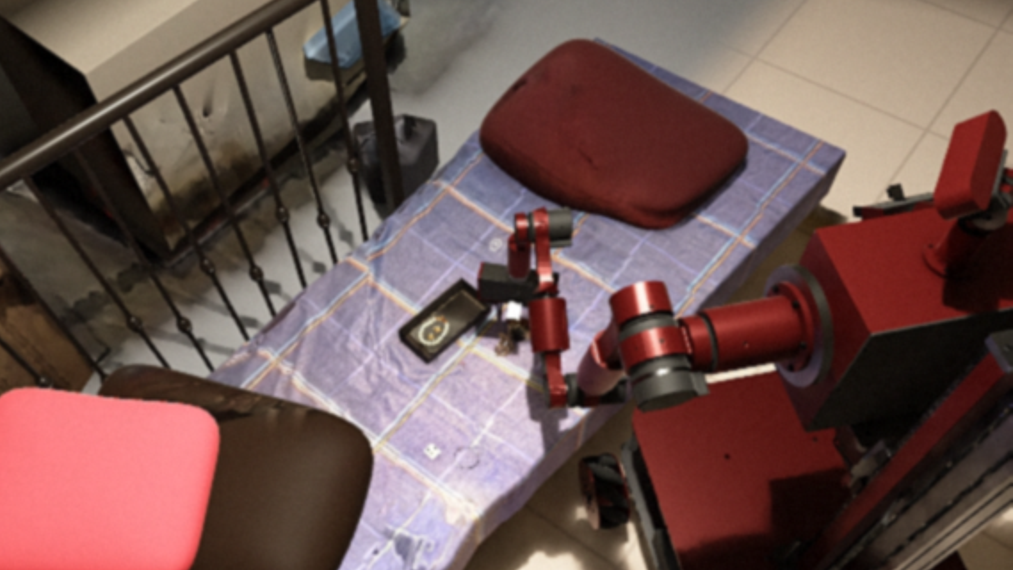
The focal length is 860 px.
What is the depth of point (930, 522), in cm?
126.4
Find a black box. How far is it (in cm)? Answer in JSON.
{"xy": [419, 348], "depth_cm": 191.9}
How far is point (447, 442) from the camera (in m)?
1.790
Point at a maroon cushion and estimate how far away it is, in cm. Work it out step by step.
Pixel: (638, 173)
Endpoints: (512, 85), (706, 201)
Apparent size = √((706 - 512)² + (201 - 85)²) = 226 px
Physical size ≈ 56.0 cm
Depth = focal length × physical size / apparent size = 860 × 56.0 / 226 = 213.1 cm
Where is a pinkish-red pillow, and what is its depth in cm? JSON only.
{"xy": [95, 510], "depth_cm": 141.5}
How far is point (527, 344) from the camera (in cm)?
190.2
